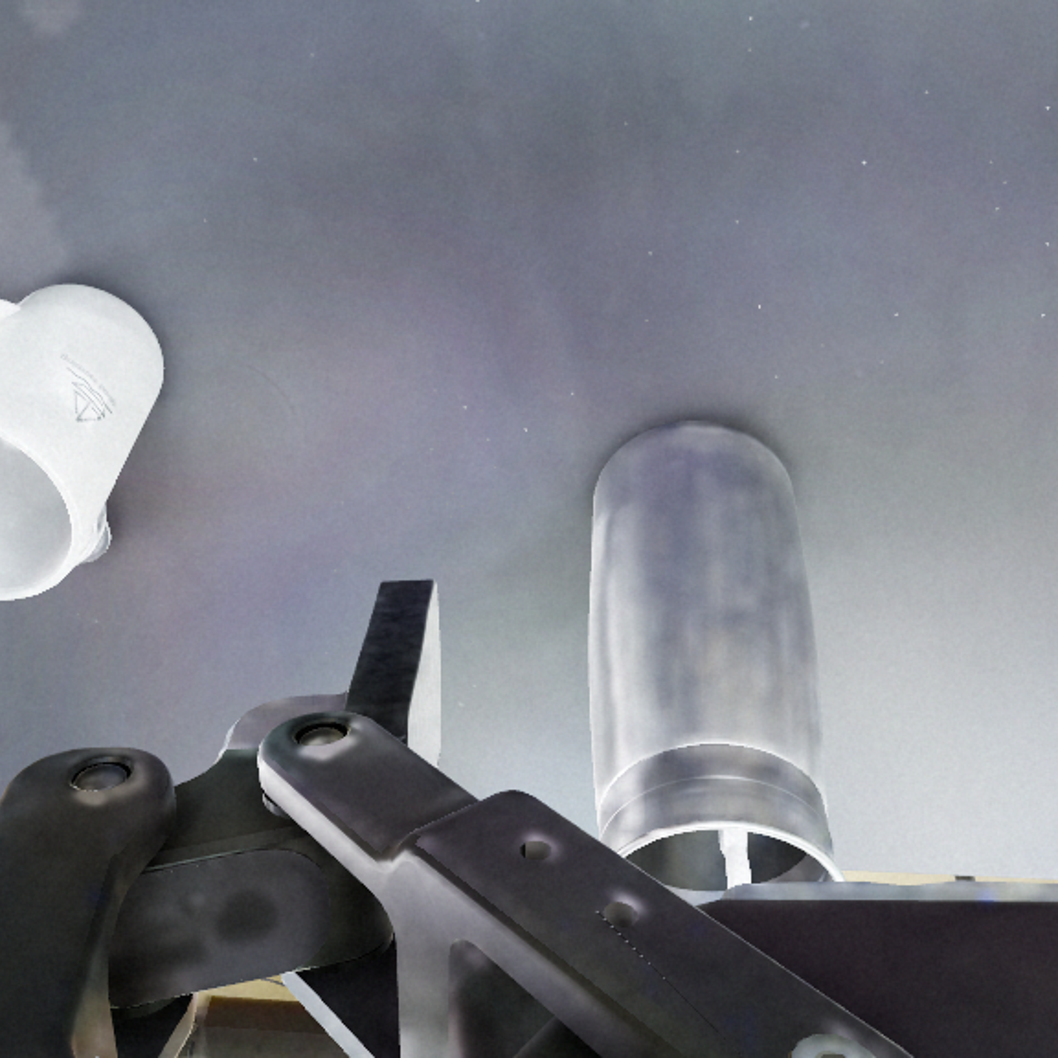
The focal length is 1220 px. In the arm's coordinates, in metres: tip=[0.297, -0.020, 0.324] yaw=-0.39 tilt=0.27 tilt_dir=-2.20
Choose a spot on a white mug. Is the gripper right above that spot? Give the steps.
White mug: pixel (32, 386)
Where the gripper would land: (676, 7)
Error right in the image: about -0.235 m
Error up in the image: about -0.118 m
Image right, in the arm's axes = (cos(yaw), sin(yaw)) = (cos(-0.39), sin(-0.39)) = (0.925, -0.380)
Image up, in the arm's axes = (-sin(yaw), cos(yaw)) = (0.380, 0.925)
Move = error right * image right + error up * image up = -0.235 * (0.925, -0.380) + (-0.118) * (0.380, 0.925) = (-0.262, -0.020) m
Target = tip + move = (0.297, -0.020) + (-0.262, -0.020) = (0.035, -0.040) m
Distance to move = sqrt((-0.262)^2 + (-0.020)^2) = 0.263 m
Lined up (within 0.02 m)? 0.263 >= 0.02, so no
